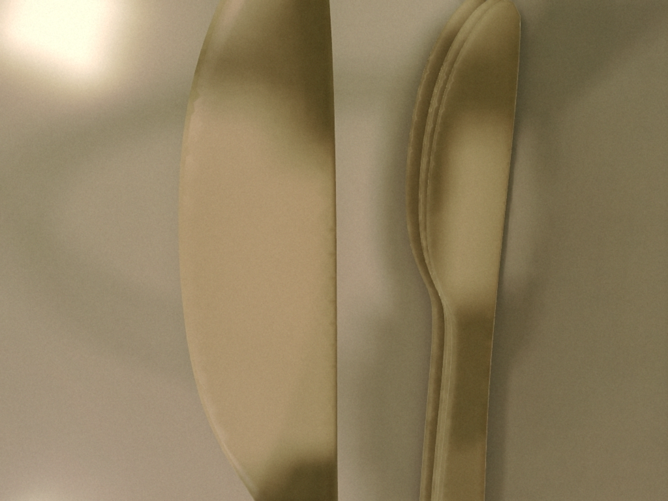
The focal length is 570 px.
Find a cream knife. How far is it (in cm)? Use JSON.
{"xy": [252, 252], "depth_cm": 6.0}
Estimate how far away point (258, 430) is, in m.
0.069
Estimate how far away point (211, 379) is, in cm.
6.6
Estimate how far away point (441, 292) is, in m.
0.127
